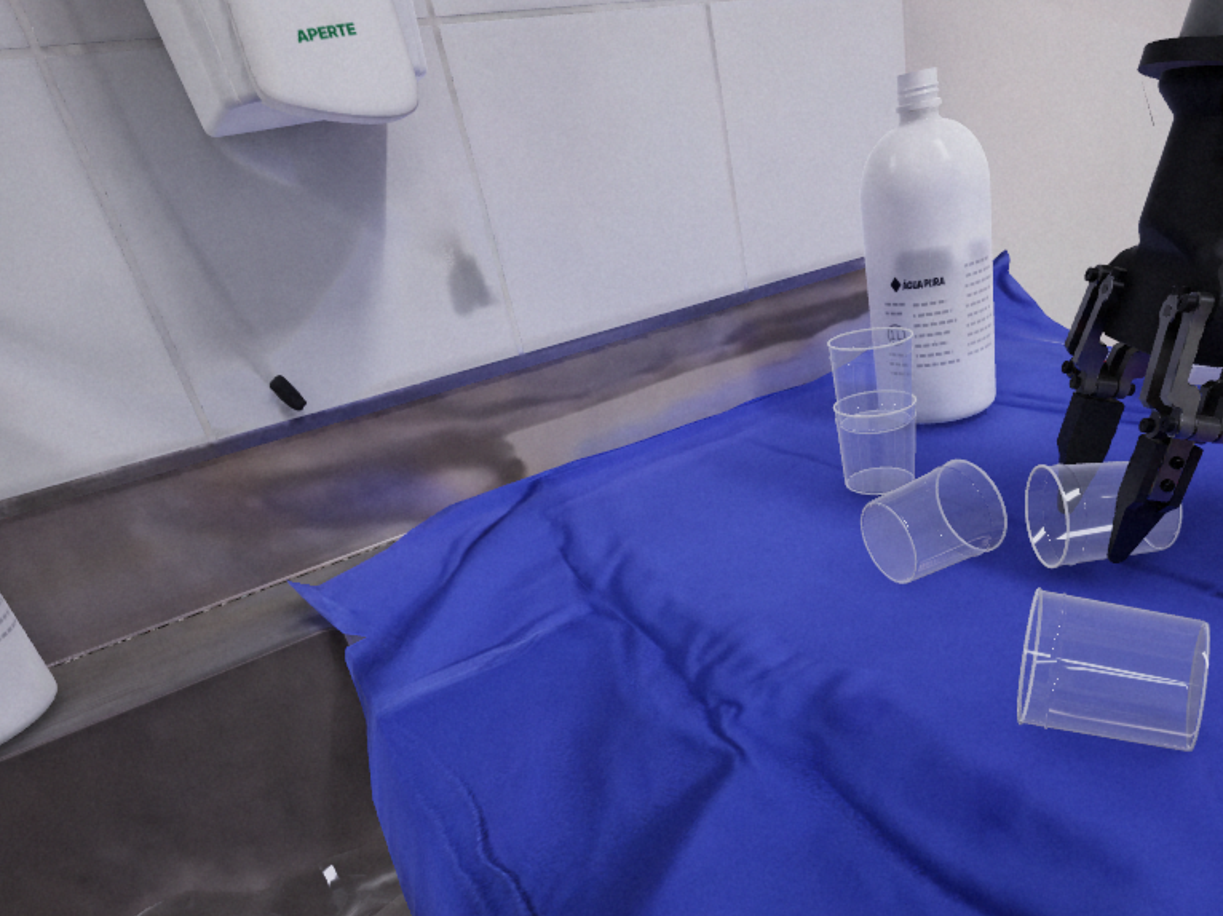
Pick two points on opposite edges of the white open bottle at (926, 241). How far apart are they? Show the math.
Physical span ≈ 22.8 cm
Edges: (917, 71), (937, 422)
Span in pixels = √((937 - 917)² + (422 - 71)²) = 352 px
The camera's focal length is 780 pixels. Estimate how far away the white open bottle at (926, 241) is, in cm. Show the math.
Distance from the camera = focal length × physical span / span in pixels = 780 × 22.8 / 352 = 50.5 cm
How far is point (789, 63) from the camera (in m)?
0.621
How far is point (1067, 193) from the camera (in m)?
0.857
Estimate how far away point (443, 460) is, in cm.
56.2
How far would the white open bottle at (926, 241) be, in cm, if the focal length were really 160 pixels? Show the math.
Distance from the camera = focal length × physical span / span in pixels = 160 × 22.8 / 352 = 10.4 cm
